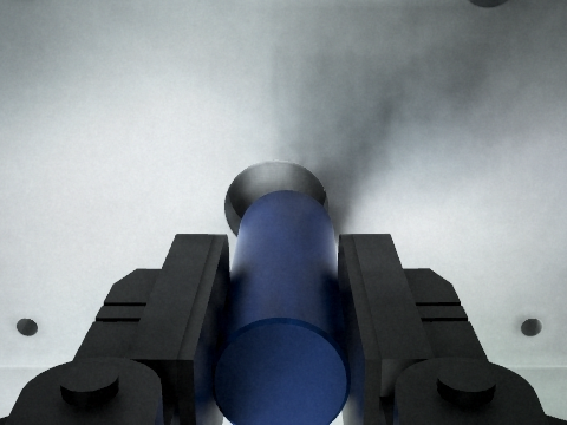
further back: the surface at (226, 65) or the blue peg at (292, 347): surface at (226, 65)
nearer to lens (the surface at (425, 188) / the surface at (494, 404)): surface at (494, 404)
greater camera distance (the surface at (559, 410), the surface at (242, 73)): surface at (559, 410)
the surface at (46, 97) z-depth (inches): 5.2
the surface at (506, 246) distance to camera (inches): 5.6
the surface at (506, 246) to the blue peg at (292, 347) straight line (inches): 2.4
